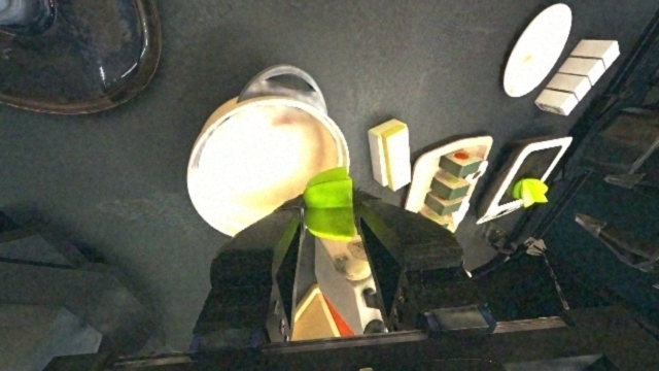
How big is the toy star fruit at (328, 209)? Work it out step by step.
True size ≈ 4.4 cm
Edge pixels: (326, 171), (330, 238)
Size in pixels = √((330 − 326)² + (238 − 171)²) = 67 px
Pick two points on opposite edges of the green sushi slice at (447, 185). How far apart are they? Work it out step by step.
True size ≈ 5.2 cm
Edge pixels: (432, 178), (465, 194)
Size in pixels = √((465 − 432)² + (194 − 178)²) = 37 px
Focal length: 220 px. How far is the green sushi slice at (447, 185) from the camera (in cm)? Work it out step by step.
Depth = focal length × true size / size in pixels = 220 × 5.2 / 37 = 30.9 cm
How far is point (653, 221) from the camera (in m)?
0.53
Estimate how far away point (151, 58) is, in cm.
13.6
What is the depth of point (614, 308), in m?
0.06
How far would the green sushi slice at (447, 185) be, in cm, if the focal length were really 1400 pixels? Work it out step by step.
Depth = focal length × true size / size in pixels = 1400 × 5.2 / 37 = 196.8 cm
